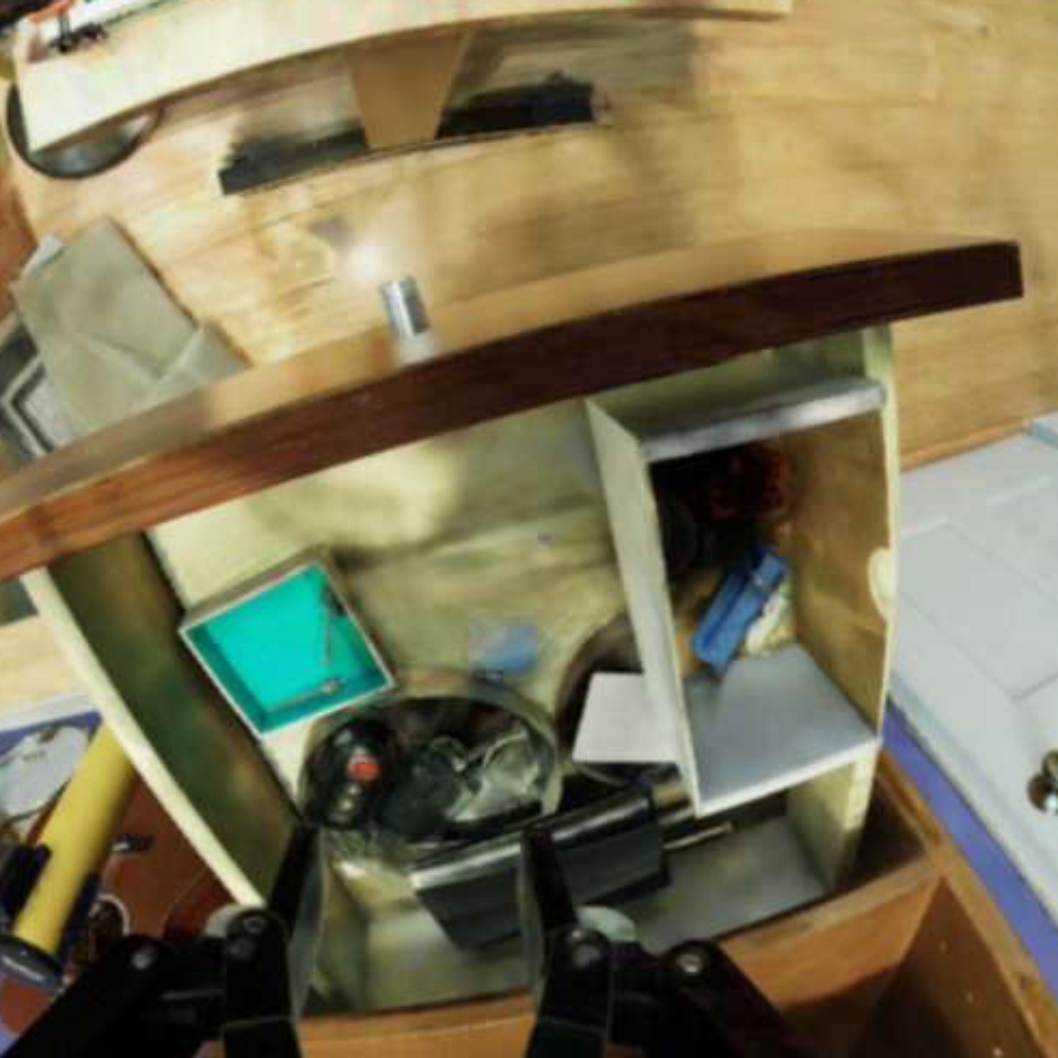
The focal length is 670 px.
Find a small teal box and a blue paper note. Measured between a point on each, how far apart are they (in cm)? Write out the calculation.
Small teal box: pixel (266, 635), depth ≈ 29.0 cm
Blue paper note: pixel (502, 650), depth ≈ 29.7 cm
Gap across the image ≈ 10.6 cm
Depth gap = 29.7 − 29.0 = 0.7 cm
Straight-line distance = √(gap across the image² + depth gap²) = √(10.6² + 0.7²) = 10.6 cm
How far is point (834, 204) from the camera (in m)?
1.050
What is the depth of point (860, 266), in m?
0.125
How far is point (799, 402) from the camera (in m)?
0.167
